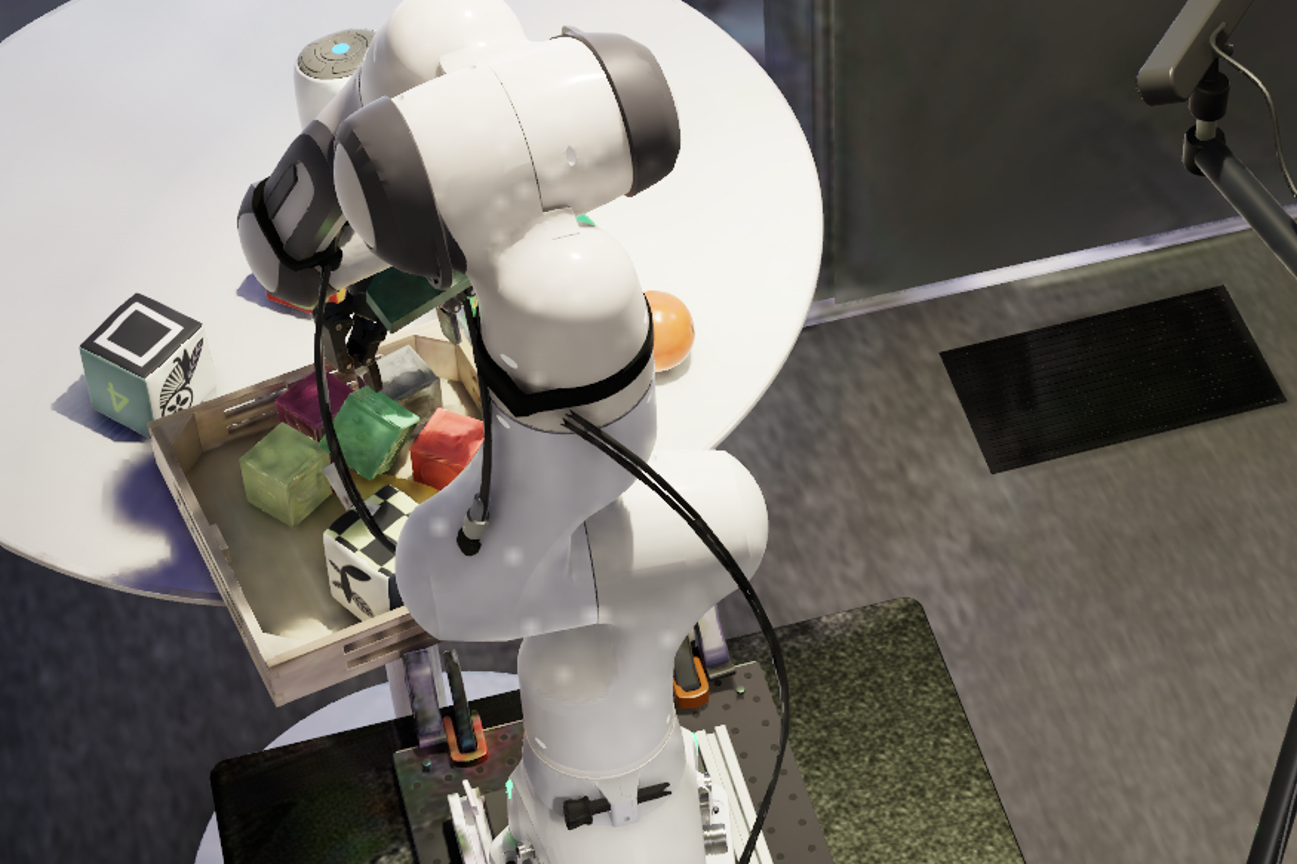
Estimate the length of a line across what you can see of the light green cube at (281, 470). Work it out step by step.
Actual size ≈ 7.4 cm
Edge pixels: (256, 443), (315, 507)
Size in pixels = √((315 - 256)² + (507 - 443)²) = 87 px
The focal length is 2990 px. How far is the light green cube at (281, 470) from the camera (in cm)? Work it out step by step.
Distance from the camera = focal length × actual size / size in pixels = 2990 × 7.4 / 87 = 254.3 cm
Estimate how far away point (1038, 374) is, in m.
4.12
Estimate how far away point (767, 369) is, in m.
2.65
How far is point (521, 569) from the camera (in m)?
1.97
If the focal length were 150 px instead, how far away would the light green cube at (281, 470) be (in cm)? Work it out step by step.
Distance from the camera = focal length × actual size / size in pixels = 150 × 7.4 / 87 = 12.8 cm
